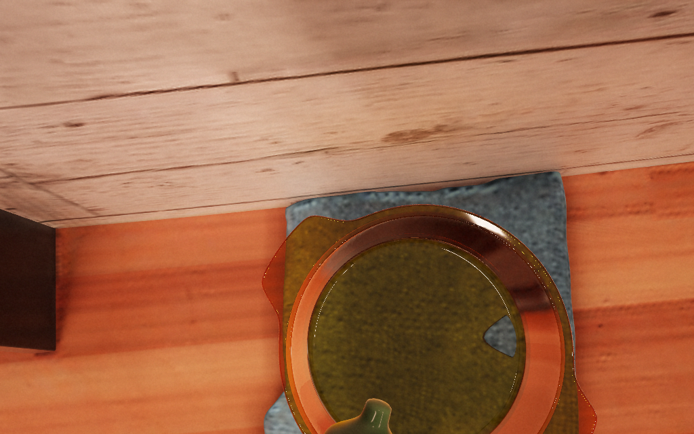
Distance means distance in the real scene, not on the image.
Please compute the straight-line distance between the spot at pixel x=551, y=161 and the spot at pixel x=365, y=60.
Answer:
11.5 centimetres
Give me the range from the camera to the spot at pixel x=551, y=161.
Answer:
The camera is 21.5 centimetres from the spot at pixel x=551, y=161.
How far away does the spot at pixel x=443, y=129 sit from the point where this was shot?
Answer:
Roughly 16.7 centimetres.
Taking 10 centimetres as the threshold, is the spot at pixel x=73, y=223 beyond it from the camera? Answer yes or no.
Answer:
yes
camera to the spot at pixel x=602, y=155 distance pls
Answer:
I'd say 21.6 centimetres.
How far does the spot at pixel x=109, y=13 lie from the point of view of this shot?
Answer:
I'd estimate 9.4 centimetres.
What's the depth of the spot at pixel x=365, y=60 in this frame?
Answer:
About 12.0 centimetres from the camera.
